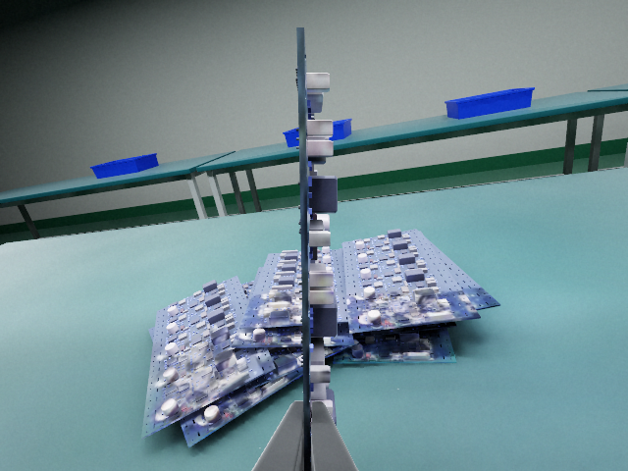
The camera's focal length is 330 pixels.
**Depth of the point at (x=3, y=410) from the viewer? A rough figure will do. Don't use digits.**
Thirty-two centimetres

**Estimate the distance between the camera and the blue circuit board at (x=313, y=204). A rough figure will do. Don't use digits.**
Nine centimetres

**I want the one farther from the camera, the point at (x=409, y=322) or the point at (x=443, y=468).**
The point at (x=409, y=322)

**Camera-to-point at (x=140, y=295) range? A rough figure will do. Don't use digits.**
Fifty centimetres

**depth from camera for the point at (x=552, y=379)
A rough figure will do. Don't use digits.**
Twenty-four centimetres

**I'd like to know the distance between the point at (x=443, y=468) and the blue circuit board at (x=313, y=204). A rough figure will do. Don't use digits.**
Twenty centimetres

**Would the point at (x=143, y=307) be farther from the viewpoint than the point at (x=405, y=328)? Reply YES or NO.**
YES

